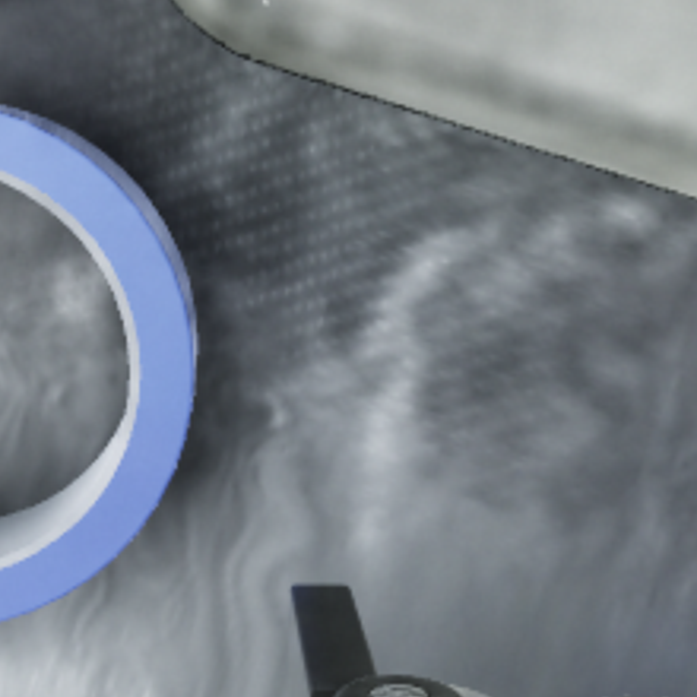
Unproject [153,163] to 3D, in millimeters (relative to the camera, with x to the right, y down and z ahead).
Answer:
(-42, -40, 329)

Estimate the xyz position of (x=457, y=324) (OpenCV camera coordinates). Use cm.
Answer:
(2.4, -0.5, 34.0)

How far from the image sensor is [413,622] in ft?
1.147

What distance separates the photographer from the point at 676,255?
0.341 metres

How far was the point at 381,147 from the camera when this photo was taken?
1.090ft

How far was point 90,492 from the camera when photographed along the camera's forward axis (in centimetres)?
30.2

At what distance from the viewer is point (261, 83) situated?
1.077 feet

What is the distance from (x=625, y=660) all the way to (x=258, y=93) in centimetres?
15.0

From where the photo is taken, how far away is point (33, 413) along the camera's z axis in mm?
335

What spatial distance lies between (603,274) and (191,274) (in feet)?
0.292

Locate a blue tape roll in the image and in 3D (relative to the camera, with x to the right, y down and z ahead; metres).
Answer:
[20, 568], at (-0.065, 0.044, 0.303)

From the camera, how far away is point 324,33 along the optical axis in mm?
464

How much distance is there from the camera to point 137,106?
1.072 ft

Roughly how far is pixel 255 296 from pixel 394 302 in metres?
0.030
